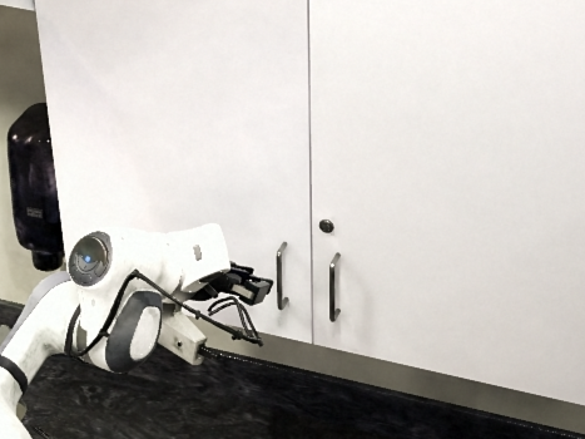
[request] So how far away from us is the door at column 442, row 97 in this picture? Report lengths in feet. Roughly is fine. Reply in plain English.
[reply] The depth is 7 feet.
[request] the depth at the spot at pixel column 558, row 317? Report lengths in feet. Roughly is fine. Reply in plain English.
[reply] I'd estimate 8 feet.
[request] Please tell me the depth of the spot at pixel column 140, row 30 as seen from the camera. Report lengths in feet. Roughly is fine. Reply in plain English.
[reply] Approximately 8 feet.
[request] Depth to the spot at pixel column 196, row 340, please. Report lengths in feet. Roughly is fine. Reply in plain English.
[reply] Depth: 7 feet.
